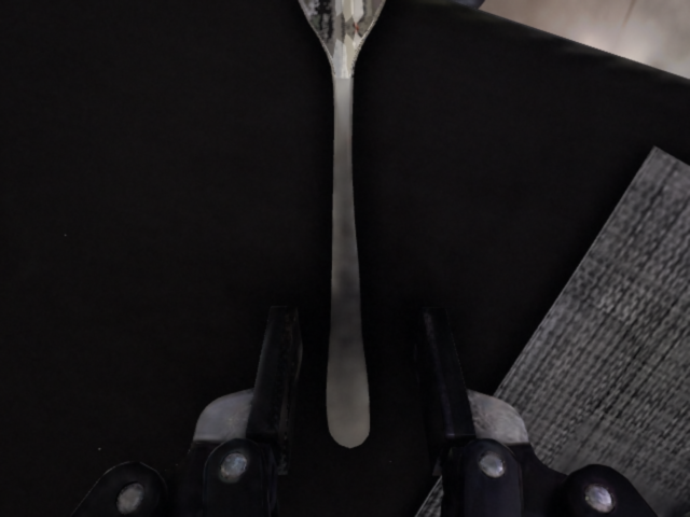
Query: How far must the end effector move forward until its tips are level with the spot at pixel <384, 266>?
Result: 0.014 meters
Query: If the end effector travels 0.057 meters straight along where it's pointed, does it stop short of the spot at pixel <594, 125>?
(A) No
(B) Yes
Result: (A) No
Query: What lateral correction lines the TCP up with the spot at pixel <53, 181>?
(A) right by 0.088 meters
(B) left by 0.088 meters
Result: (B) left by 0.088 meters
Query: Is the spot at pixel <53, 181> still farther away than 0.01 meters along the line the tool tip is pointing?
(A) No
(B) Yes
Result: (B) Yes
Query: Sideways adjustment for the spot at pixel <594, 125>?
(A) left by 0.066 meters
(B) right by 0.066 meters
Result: (B) right by 0.066 meters
